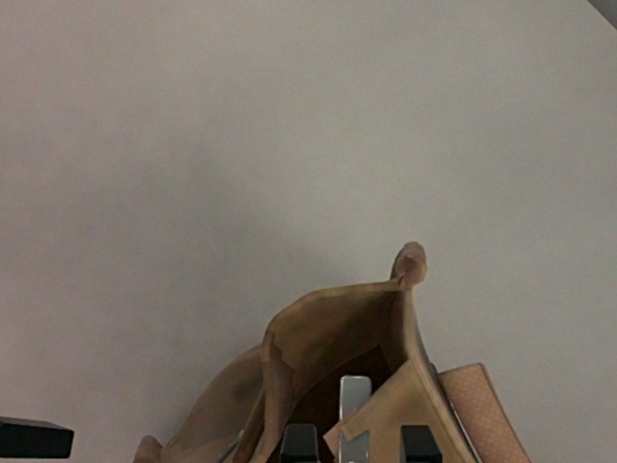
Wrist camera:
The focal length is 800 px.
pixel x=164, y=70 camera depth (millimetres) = 463
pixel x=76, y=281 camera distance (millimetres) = 441
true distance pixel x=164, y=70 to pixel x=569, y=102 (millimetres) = 234
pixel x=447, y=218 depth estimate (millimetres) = 444
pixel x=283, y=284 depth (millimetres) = 439
